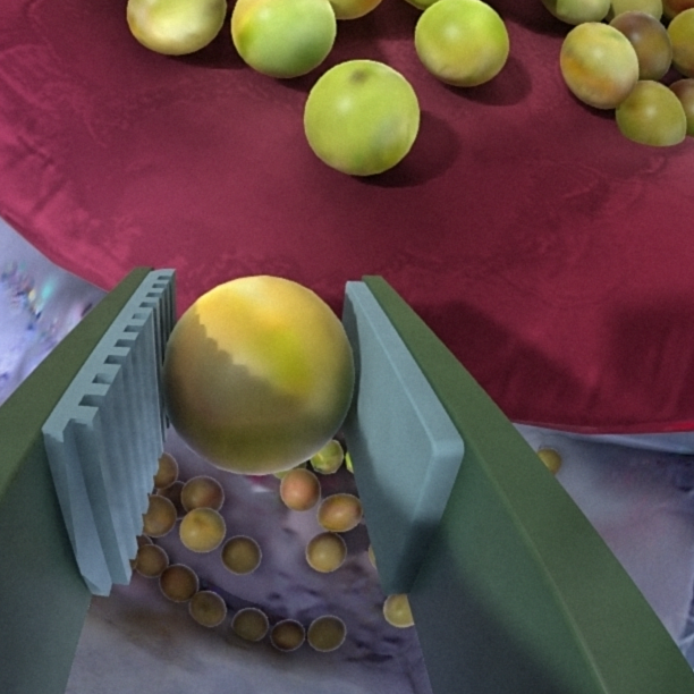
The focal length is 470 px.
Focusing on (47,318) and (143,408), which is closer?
(143,408)

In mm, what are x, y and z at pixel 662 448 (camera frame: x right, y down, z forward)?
(237, 78, 292)

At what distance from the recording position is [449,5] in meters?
0.120

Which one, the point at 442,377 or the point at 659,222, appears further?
the point at 659,222

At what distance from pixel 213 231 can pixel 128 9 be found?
7.6 centimetres

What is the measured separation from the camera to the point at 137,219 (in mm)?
109

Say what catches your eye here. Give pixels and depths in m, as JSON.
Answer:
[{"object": "plums", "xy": [205, 608], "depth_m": 0.333}, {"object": "plum", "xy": [269, 336], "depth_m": 0.059}]

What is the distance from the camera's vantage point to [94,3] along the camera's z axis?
11.1cm

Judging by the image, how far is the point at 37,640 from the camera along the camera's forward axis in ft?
0.089

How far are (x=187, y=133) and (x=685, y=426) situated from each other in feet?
0.534

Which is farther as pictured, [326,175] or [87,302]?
[87,302]

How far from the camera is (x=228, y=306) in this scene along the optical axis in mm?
62

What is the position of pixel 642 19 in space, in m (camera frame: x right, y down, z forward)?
(0.125, -0.123, 0.130)

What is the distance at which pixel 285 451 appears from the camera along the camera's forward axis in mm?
63

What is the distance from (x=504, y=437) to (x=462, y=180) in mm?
117

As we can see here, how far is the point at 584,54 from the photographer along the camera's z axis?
13.4cm

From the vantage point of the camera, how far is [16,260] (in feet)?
0.644

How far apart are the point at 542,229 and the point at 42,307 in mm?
276
